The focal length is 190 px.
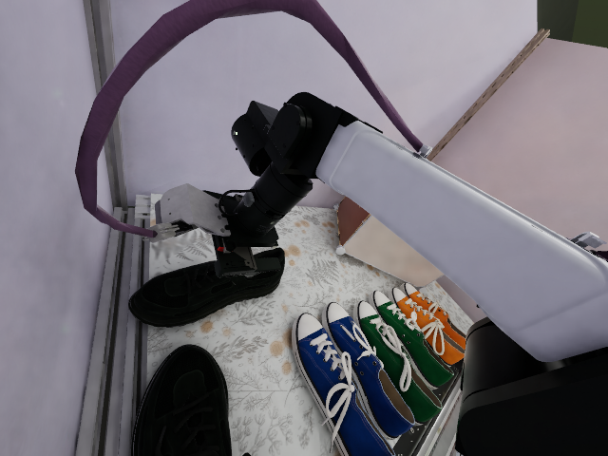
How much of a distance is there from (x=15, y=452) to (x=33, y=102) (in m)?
0.262

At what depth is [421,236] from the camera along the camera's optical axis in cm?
13.0

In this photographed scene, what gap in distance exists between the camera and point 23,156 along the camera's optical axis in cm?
14.3

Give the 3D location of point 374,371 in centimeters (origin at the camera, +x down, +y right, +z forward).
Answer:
(29.2, 14.4, 38.8)

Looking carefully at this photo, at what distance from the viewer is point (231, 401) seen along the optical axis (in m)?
0.304

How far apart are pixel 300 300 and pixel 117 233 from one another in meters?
0.458

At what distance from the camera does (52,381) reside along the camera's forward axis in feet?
0.611

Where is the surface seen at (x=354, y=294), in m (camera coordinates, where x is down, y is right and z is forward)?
(0.210, 0.162, 0.609)

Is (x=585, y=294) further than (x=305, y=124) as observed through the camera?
No

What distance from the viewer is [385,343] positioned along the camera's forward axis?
0.458 meters

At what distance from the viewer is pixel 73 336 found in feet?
0.779

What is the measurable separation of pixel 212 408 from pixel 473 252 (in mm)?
336

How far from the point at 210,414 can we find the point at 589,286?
0.358m

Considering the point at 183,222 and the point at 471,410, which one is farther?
the point at 183,222

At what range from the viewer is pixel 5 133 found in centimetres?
12.5

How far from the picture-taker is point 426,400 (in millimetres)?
387

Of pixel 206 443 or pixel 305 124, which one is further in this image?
pixel 206 443

